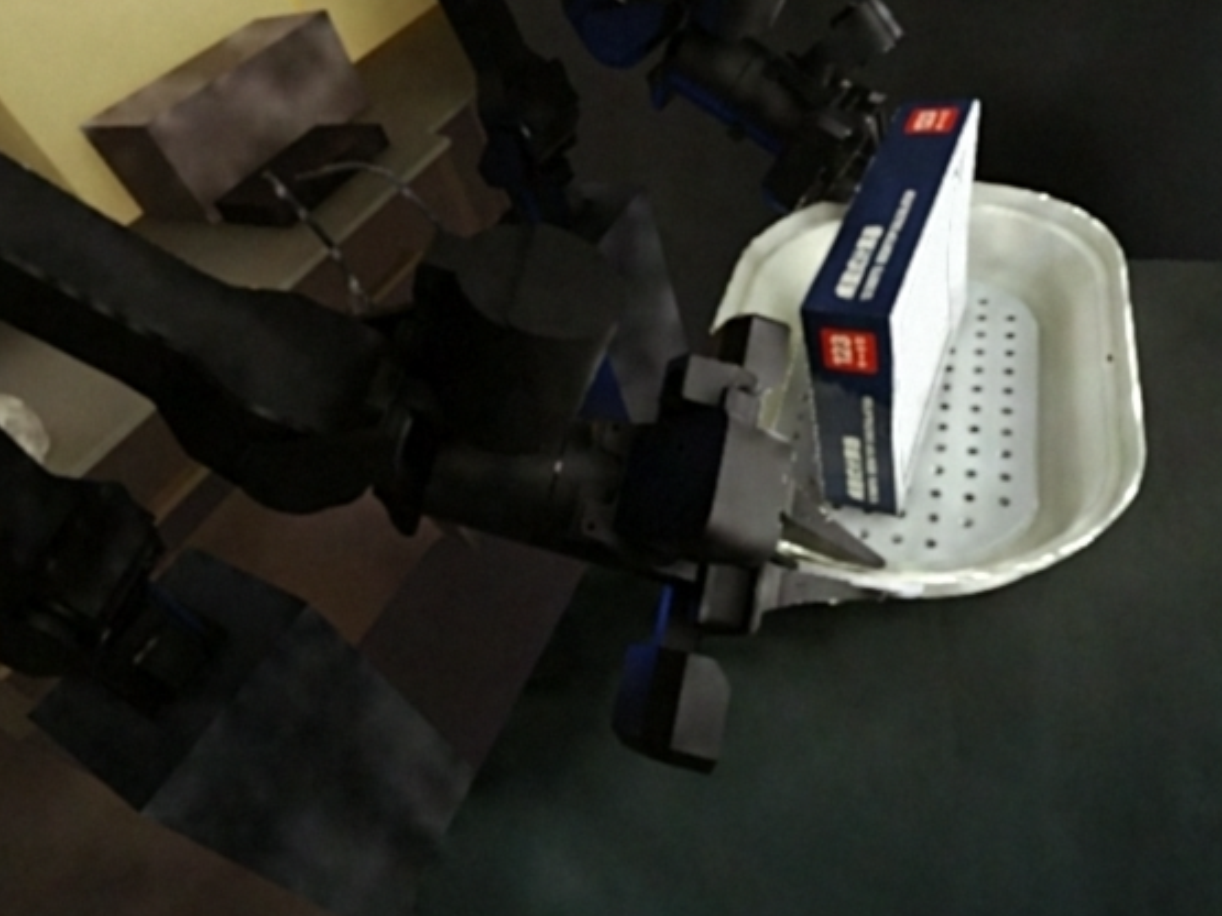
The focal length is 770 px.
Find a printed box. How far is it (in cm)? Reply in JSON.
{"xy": [857, 302], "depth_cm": 31.9}
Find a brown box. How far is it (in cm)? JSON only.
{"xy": [177, 150], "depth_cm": 107.6}
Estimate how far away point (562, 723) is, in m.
0.40
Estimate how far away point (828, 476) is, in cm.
39.8
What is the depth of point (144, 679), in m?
0.46
